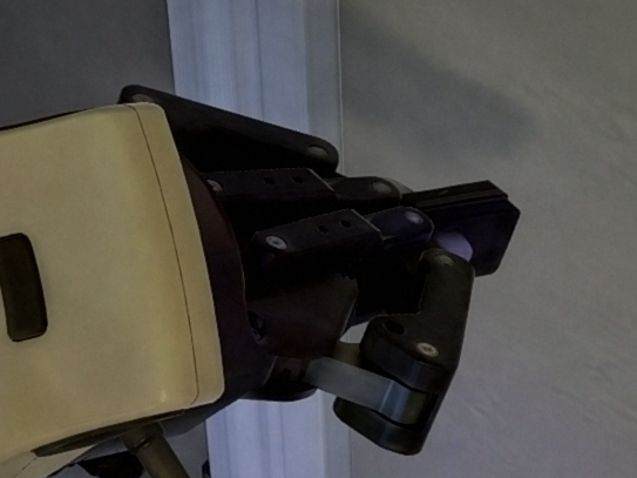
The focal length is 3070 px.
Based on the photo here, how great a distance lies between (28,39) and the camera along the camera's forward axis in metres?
1.06

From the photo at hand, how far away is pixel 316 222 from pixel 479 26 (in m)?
0.15

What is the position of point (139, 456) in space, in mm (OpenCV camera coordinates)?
(-39, 47, 669)

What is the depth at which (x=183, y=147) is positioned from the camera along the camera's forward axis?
0.78 metres

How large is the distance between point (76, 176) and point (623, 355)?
0.35 metres

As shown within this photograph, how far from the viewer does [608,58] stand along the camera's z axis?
0.85 meters

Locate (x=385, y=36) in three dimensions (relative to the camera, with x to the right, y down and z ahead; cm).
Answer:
(2.0, -6.0, 91.1)

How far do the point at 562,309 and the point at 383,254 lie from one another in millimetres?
186

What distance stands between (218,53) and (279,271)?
23.7 centimetres

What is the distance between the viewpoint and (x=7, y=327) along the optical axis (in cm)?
62.9

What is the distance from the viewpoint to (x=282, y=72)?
930mm

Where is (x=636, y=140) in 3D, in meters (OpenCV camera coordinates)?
(0.089, -0.028, 0.861)

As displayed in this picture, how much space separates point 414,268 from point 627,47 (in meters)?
0.11

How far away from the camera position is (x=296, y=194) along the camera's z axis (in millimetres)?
760

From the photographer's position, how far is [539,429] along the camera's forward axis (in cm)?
99.5

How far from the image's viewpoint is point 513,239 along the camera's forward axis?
3.065 ft

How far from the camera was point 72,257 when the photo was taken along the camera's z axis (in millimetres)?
623

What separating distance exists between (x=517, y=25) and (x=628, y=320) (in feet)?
0.36
